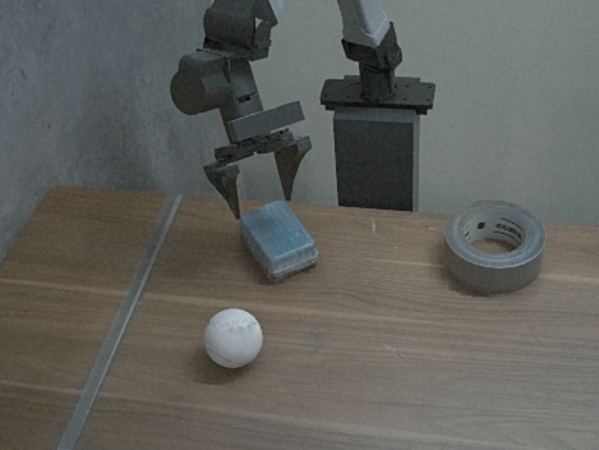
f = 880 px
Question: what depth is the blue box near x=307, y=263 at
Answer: From where the picture was taken, the blue box near x=307, y=263 is about 1.23 m away.

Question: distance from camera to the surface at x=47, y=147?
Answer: The distance between the camera and the surface at x=47, y=147 comes out to 1.42 m.

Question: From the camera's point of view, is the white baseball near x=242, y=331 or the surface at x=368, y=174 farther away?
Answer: Between the surface at x=368, y=174 and the white baseball near x=242, y=331, the greater distance from the camera belongs to the surface at x=368, y=174.

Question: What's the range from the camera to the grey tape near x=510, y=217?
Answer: In camera coordinates, the grey tape near x=510, y=217 has a depth of 1.23 m.

